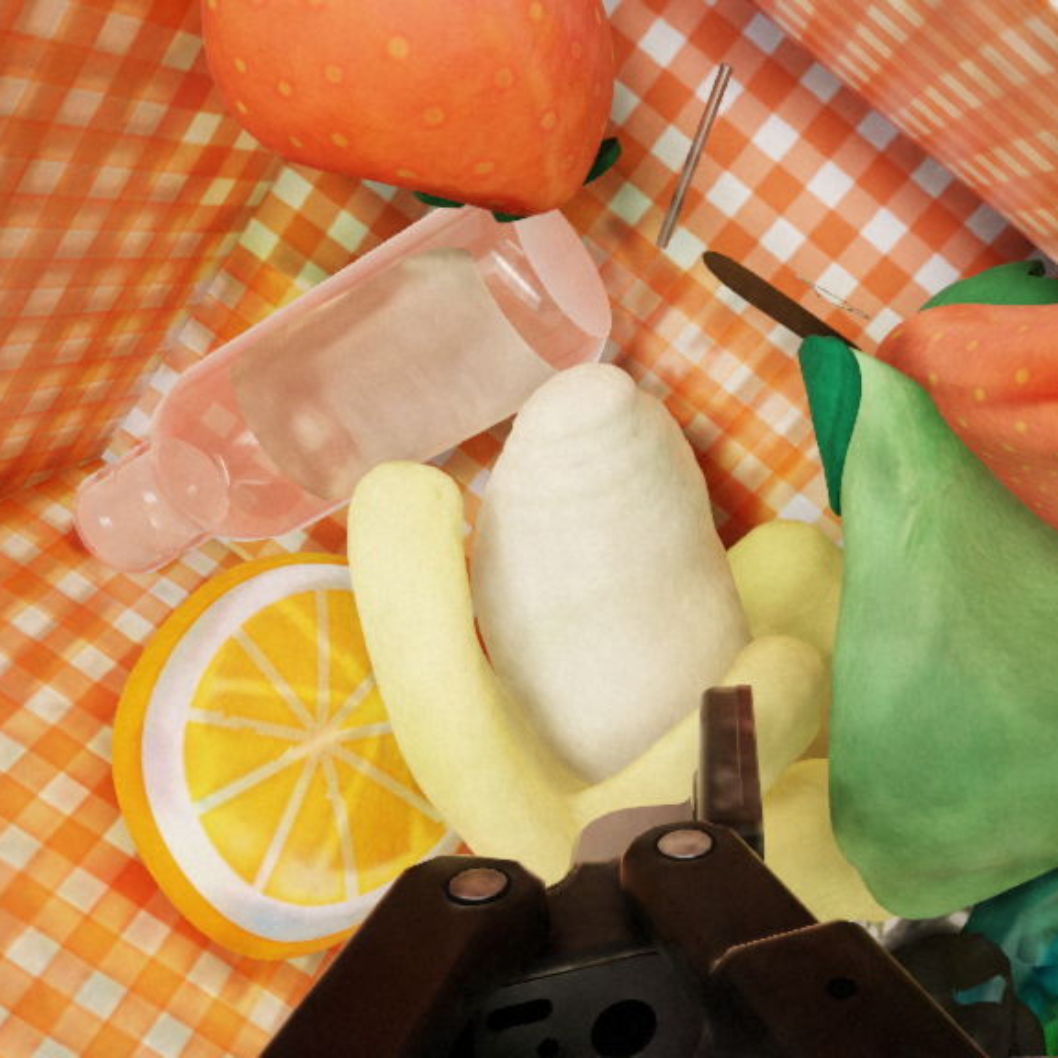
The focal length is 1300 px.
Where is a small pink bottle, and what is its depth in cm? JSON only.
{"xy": [439, 348], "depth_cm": 18.1}
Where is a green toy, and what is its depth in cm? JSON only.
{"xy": [1018, 667], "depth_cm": 15.7}
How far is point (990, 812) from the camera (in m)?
0.159
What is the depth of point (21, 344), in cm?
18.4
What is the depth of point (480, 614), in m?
0.195
